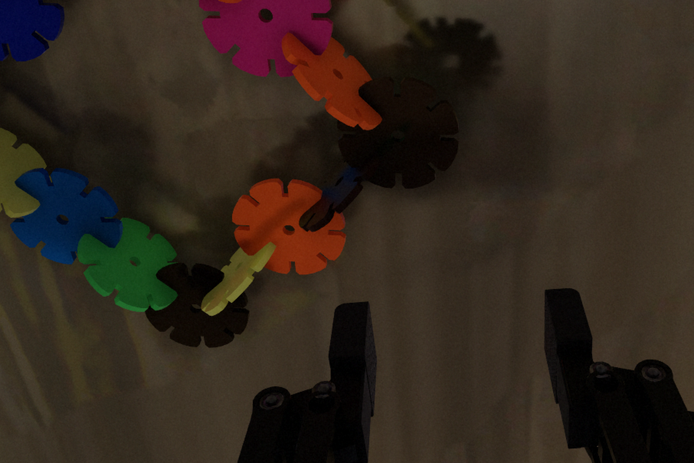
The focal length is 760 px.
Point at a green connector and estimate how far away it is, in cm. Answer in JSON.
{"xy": [111, 261], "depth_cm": 22.0}
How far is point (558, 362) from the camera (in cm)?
16.3
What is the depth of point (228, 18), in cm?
18.6
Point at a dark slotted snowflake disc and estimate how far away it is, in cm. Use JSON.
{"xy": [338, 184], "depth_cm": 21.1}
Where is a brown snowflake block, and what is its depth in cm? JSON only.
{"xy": [420, 146], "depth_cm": 20.2}
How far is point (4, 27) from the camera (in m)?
0.189
